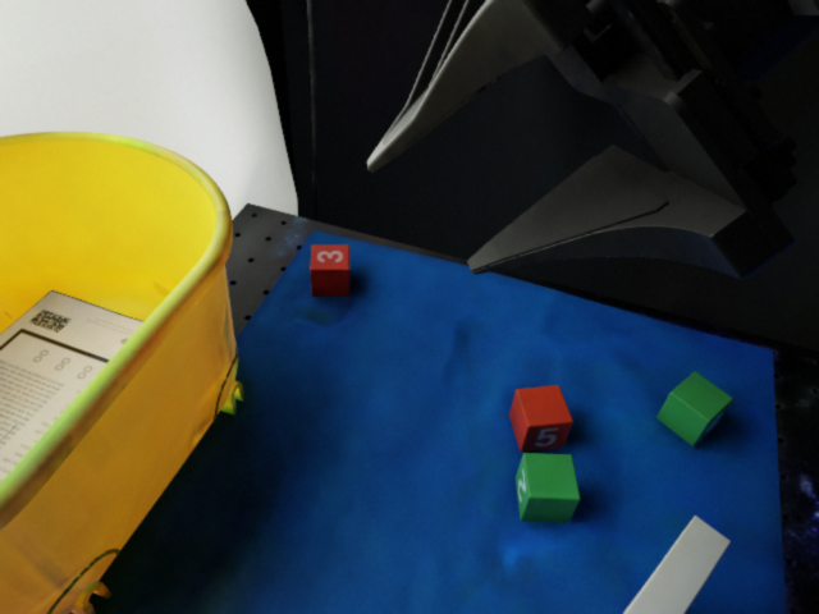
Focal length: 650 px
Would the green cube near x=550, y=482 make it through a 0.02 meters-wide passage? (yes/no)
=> No.
